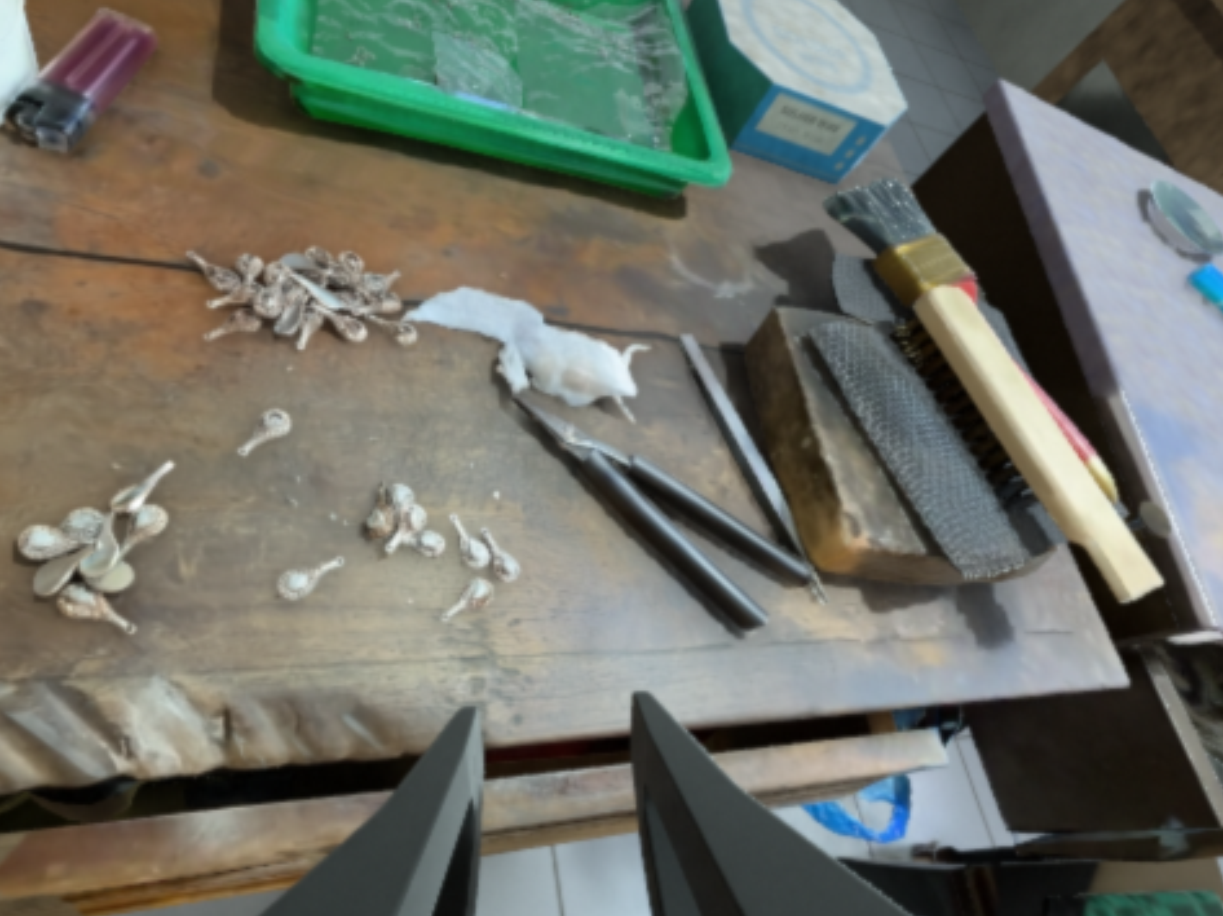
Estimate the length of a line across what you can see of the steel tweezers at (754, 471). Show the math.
True size ~ 12.4 cm
Edge pixels: (679, 336), (804, 560)
Size in the image = sqrt((804 - 679)**2 + (560 - 336)**2) = 257 px
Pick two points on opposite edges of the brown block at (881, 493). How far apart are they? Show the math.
True size ~ 15.0 cm
Edge pixels: (749, 340), (957, 581)
Size in the image = sqrt((957 - 749)**2 + (581 - 340)**2) = 318 px
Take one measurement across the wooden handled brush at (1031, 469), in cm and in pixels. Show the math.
True size ~ 15.7 cm
Edge pixels: (916, 300), (1122, 602)
Size in the image = sqrt((1122 - 916)**2 + (602 - 300)**2) = 366 px
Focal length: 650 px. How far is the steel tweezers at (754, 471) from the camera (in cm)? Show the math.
Distance = focal length * true size / size in the image = 650 * 12.4 / 257 = 31.4 cm
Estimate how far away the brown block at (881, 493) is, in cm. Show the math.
Distance = focal length * true size / size in the image = 650 * 15.0 / 318 = 30.7 cm
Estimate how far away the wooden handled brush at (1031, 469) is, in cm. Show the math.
Distance = focal length * true size / size in the image = 650 * 15.7 / 366 = 27.9 cm
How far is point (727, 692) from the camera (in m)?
0.26
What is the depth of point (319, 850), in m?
0.23
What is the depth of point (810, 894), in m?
0.06
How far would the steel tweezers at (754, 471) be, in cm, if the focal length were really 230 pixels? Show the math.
Distance = focal length * true size / size in the image = 230 * 12.4 / 257 = 11.1 cm
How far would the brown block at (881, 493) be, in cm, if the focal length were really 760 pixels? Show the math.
Distance = focal length * true size / size in the image = 760 * 15.0 / 318 = 35.8 cm
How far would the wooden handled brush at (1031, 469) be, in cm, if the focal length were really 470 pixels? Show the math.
Distance = focal length * true size / size in the image = 470 * 15.7 / 366 = 20.2 cm
